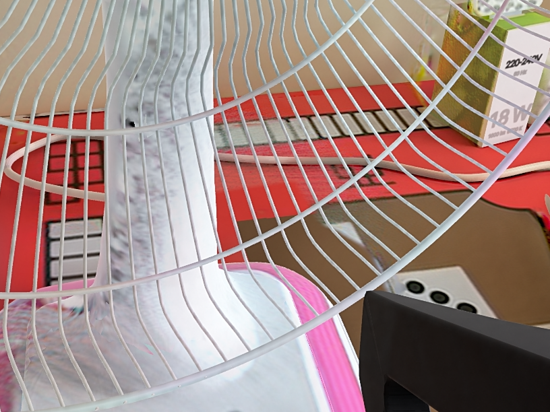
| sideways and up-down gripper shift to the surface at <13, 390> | Left: 4 inches; down: 7 inches. |
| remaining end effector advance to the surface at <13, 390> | 10 inches. |
